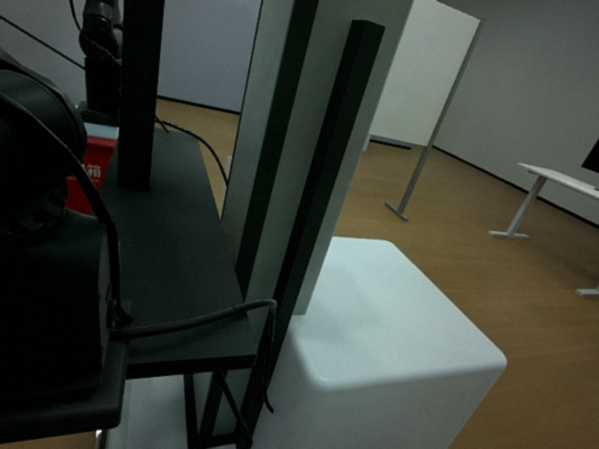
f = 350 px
The distance between the lens and the spot at pixel (83, 152) is 7.8 inches.
Measured from the camera, the closer of the spot at pixel (153, 291) and the spot at pixel (37, 96) is the spot at pixel (37, 96).
From the spot at pixel (296, 255) to the spot at pixel (83, 152) it is 13.1 inches.
The range from the camera to the spot at pixel (67, 358) is 7.6 inches.
In this photo, of the spot at pixel (216, 427) and the spot at pixel (209, 210), the one closer to the camera is the spot at pixel (209, 210).
By my estimate, the spot at pixel (296, 255) is 19.5 inches from the camera.
The distance from the spot at pixel (209, 210) to the spot at pixel (153, 291) is 7.1 inches.
